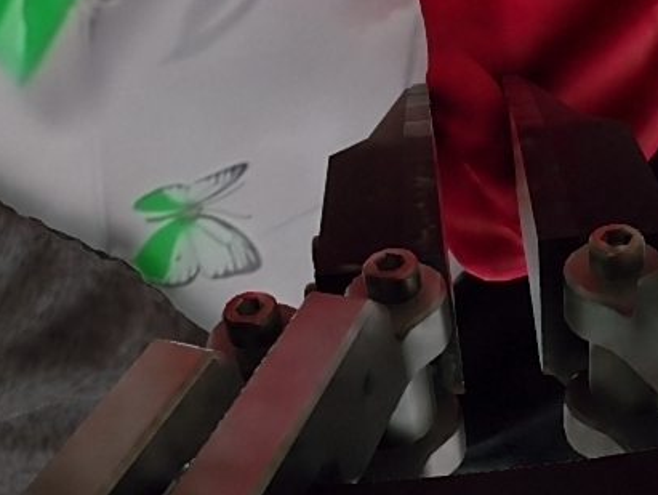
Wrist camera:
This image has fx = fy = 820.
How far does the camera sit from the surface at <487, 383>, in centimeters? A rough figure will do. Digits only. 30
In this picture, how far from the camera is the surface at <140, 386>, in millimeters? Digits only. 60
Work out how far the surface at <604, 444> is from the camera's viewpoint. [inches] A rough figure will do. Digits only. 3
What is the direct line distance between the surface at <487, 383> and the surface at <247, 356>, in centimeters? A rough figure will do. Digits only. 24
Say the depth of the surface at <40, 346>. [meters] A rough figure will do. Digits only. 0.25
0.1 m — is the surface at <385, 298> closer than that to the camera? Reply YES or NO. YES
